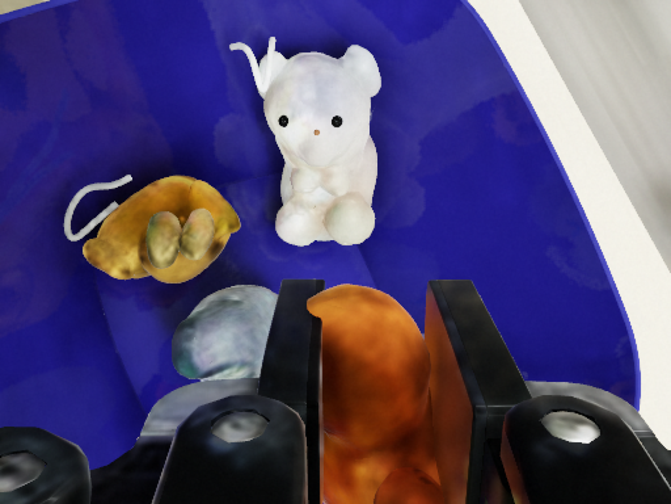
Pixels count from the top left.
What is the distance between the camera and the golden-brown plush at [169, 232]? About 19.8 cm.
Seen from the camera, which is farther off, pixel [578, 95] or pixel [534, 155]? Pixel [578, 95].
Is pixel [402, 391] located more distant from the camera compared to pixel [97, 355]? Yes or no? No.
